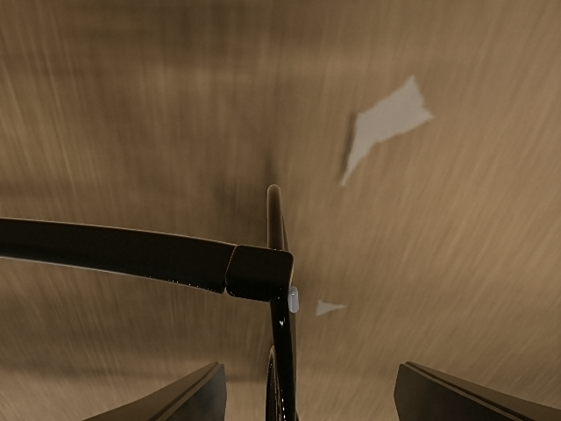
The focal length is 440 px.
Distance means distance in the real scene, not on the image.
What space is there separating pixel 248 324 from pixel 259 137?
83 millimetres

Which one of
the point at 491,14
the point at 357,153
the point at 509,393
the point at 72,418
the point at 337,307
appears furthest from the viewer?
the point at 72,418

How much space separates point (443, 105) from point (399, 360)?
0.12 m

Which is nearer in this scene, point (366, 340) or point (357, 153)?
point (357, 153)

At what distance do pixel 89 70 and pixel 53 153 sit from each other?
2.8 cm

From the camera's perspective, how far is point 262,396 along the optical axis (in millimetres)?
206

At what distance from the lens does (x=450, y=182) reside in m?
0.12

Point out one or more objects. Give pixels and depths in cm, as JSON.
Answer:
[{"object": "dark glasses", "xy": [205, 269], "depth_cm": 7.1}]

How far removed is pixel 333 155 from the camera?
112 millimetres

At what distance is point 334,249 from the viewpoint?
0.14 m

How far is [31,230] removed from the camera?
7.7 centimetres

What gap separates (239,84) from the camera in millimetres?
100

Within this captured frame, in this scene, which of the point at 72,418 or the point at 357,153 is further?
the point at 72,418

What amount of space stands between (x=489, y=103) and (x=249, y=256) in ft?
0.23

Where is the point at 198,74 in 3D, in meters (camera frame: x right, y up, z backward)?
(-0.018, 0.031, -0.098)

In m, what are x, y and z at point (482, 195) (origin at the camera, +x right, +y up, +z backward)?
(0.056, 0.004, -0.120)

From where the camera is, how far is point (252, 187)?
0.394 ft

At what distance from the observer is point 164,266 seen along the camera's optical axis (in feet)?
0.23
